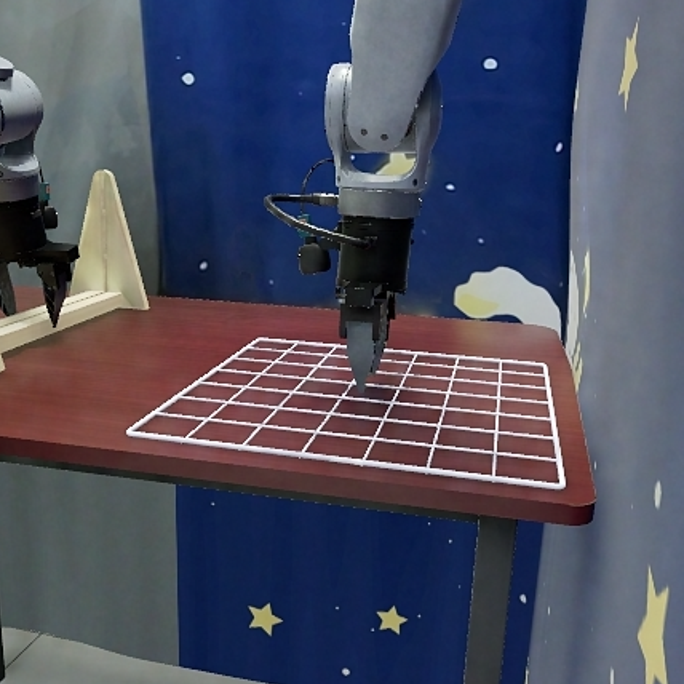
Prompt: How far does the camera sit from the white wire grid panel at pixel (219, 368)?
Response: 82.2 cm

Prompt: Not the pixel distance, the real one: how far is the white wire grid panel at pixel (219, 368) from point (377, 336)?
Response: 22.2 cm

Prompt: For this image, determine the depth of point (264, 411).
Response: 70.0 cm

Prompt: How far away does point (99, 325) sit from the point where this was shot?
Response: 101.0 cm

